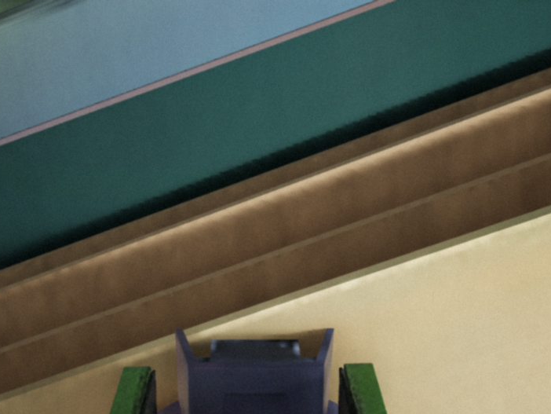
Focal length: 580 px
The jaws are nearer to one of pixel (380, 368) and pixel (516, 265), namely pixel (380, 368).
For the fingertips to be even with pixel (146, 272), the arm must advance 3 in.
